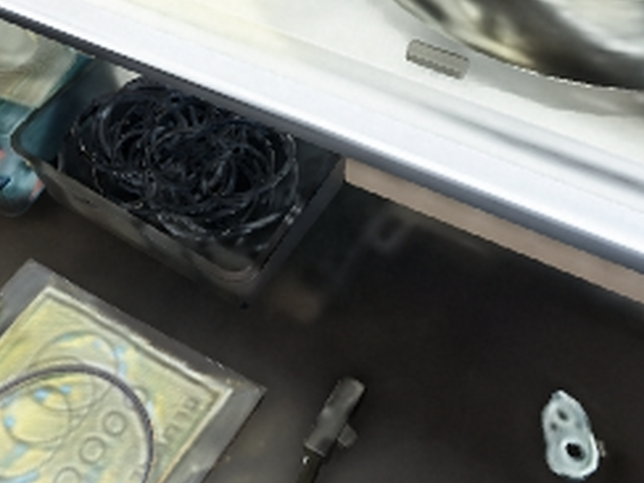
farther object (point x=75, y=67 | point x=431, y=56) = point x=75, y=67
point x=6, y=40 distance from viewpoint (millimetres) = 445
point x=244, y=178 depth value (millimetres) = 451
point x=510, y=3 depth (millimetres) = 124
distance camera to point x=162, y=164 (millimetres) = 432
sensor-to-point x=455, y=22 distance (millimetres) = 135
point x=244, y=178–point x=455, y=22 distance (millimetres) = 323
